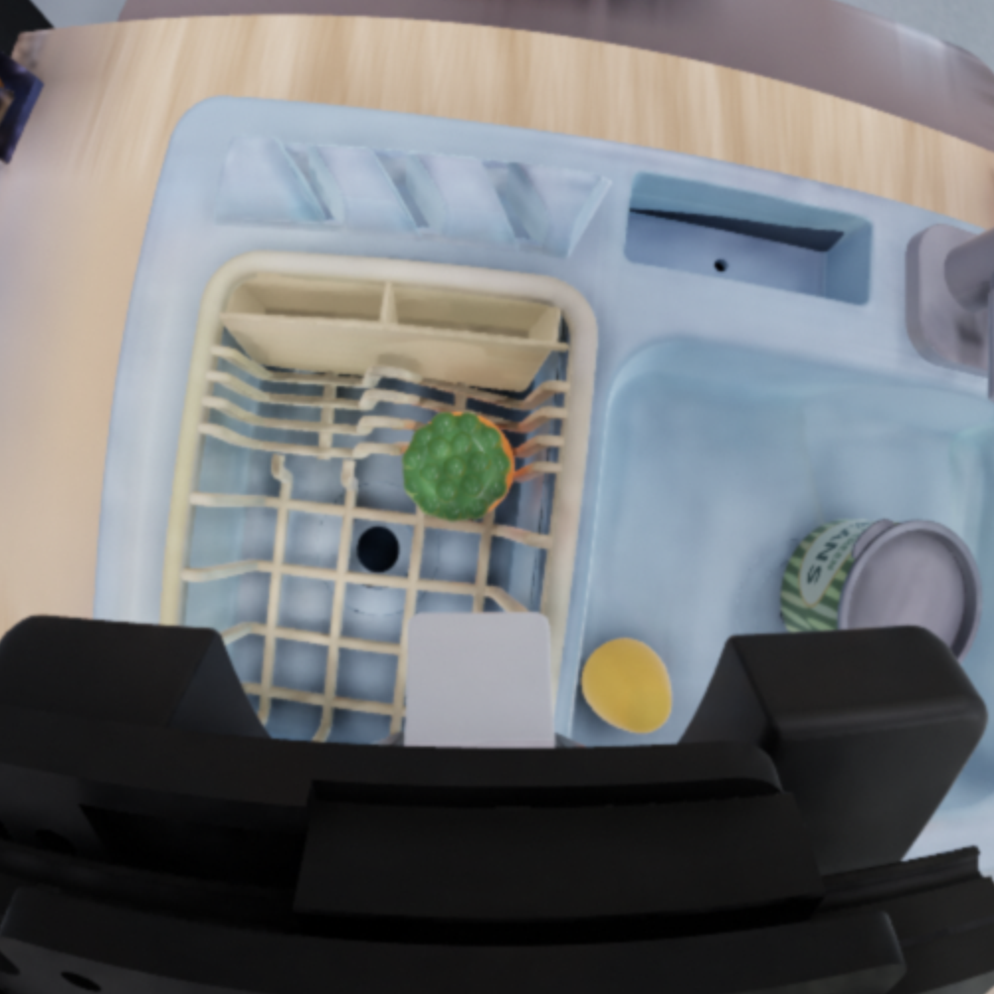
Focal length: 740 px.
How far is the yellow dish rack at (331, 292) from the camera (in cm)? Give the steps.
Physical size ≈ 12.8 cm
Opposite edges: (172, 479), (577, 524)
Apparent size = sqrt((577 - 172)^2 + (524 - 479)^2) = 407 px
Distance = focal length * physical size / apparent size = 740 * 12.8 / 407 = 23.3 cm
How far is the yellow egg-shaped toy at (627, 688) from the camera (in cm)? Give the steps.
Physical size ≈ 3.1 cm
Opposite edges: (600, 716), (659, 657)
Apparent size = sqrt((659 - 600)^2 + (716 - 657)^2) = 83 px
Distance = focal length * physical size / apparent size = 740 * 3.1 / 83 = 27.6 cm
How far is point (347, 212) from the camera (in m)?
0.22
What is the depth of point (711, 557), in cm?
28.8
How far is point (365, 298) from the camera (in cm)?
24.4
